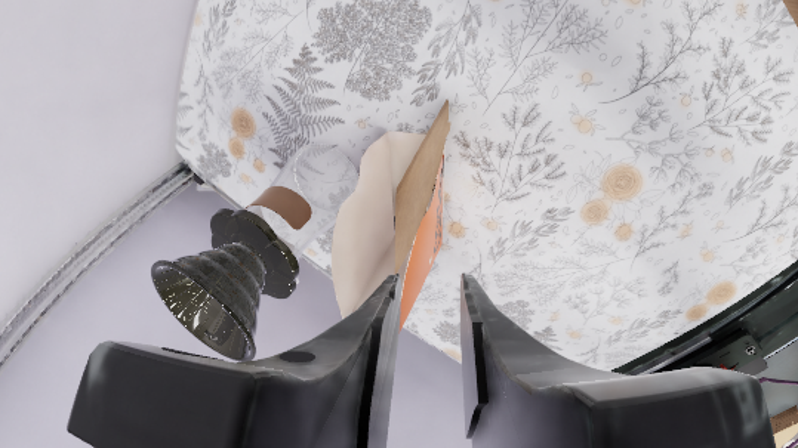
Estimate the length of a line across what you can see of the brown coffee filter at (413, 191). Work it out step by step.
Actual size ~ 13.0 cm
Endpoints: (395, 247), (442, 105)
Apparent size = sqrt((442 - 395)**2 + (247 - 105)**2) = 150 px
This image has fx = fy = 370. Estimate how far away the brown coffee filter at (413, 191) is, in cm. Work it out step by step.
Depth = focal length * actual size / apparent size = 370 * 13.0 / 150 = 32.1 cm
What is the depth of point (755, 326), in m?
0.344
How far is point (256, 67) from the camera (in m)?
0.336
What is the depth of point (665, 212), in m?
0.309
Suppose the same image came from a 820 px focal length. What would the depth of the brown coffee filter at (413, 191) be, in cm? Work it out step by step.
Depth = focal length * actual size / apparent size = 820 * 13.0 / 150 = 71.1 cm
